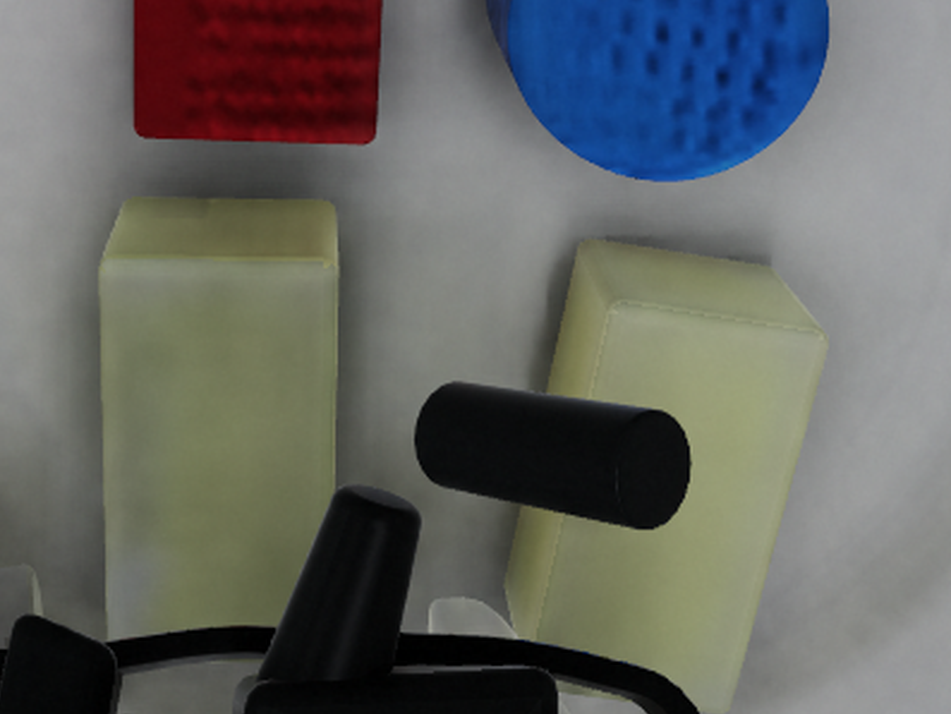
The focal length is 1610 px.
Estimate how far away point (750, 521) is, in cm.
14.8
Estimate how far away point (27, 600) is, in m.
0.13
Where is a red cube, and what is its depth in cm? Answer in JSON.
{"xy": [259, 29], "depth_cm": 13.3}
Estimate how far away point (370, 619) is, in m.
0.06
